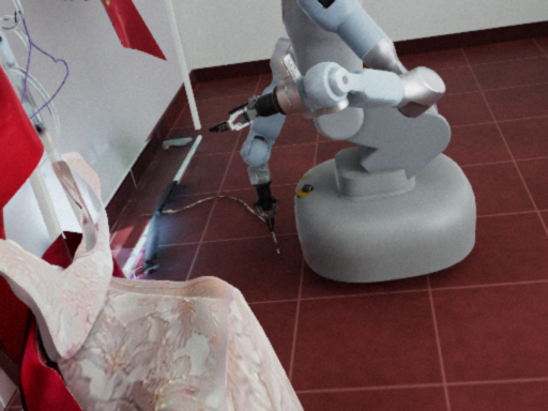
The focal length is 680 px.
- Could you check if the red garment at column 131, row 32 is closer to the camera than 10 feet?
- yes
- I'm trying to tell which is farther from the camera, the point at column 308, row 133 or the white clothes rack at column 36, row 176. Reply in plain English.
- It would be the point at column 308, row 133.
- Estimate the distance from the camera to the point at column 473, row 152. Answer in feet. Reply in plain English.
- Its depth is about 9.2 feet.
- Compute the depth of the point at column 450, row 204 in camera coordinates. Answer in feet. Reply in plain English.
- The point at column 450, row 204 sits about 6.6 feet away.
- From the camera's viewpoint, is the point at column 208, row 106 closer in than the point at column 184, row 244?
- no
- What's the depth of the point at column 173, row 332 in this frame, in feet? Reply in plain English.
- Roughly 3.4 feet.
